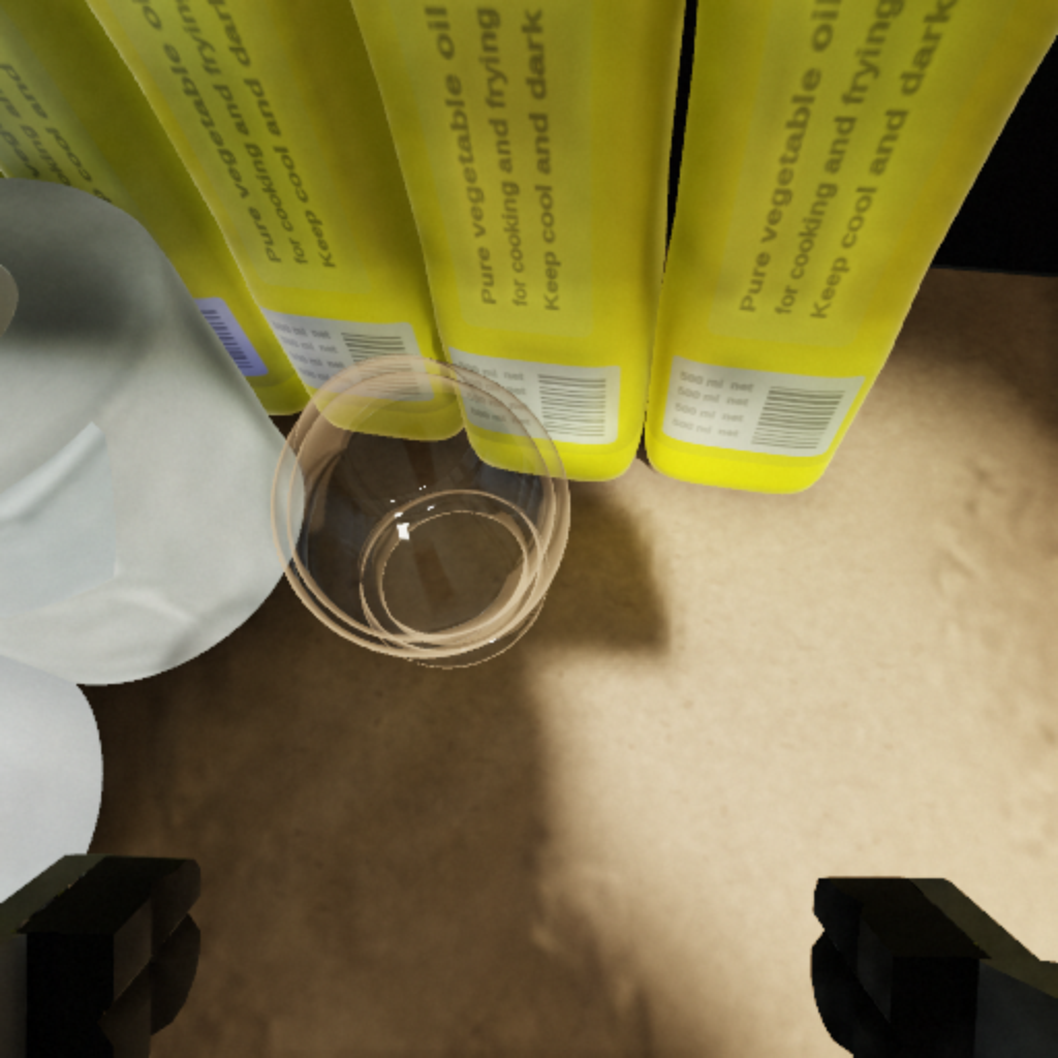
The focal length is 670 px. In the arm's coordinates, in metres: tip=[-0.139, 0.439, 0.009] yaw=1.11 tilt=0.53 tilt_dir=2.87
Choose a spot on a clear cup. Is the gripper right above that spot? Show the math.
Clear cup: at (430, 558)
Where the gripper would land: (551, 900)
Offset right in the image: about -0.022 m
Offset up in the image: about 0.063 m
Image right, in the arm's axes = (cos(yaw), sin(yaw)) = (cos(1.11), sin(1.11)) = (0.445, 0.896)
Image up, in the arm's axes = (-sin(yaw), cos(yaw)) = (-0.896, 0.445)
Move = offset right * image right + offset up * image up = -0.022 * (0.445, 0.896) + 0.063 * (-0.896, 0.445) = (-0.066, 0.008) m
Target = tip + move = (-0.139, 0.439) + (-0.066, 0.008) = (-0.205, 0.447) m
Distance to move = sqrt((-0.066)^2 + 0.008^2) = 0.066 m
Lined up (within 0.02 m)? 0.066 >= 0.02, so no
